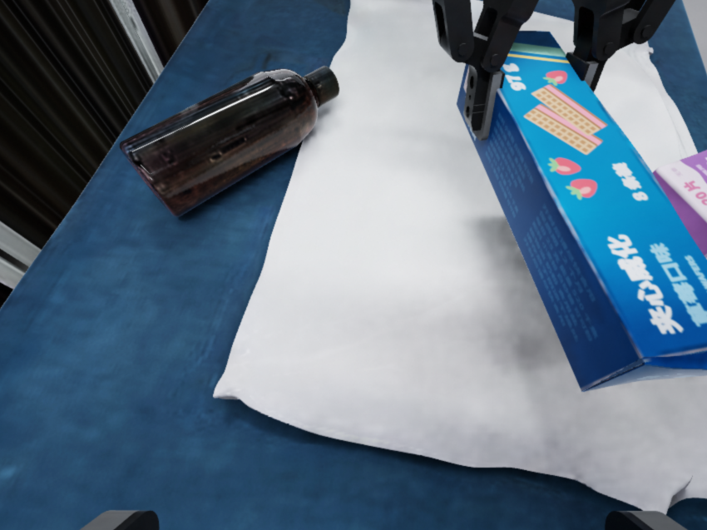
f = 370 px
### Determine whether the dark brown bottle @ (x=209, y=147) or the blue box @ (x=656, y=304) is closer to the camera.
the blue box

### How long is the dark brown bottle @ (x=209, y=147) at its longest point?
roughly 16.1 centimetres

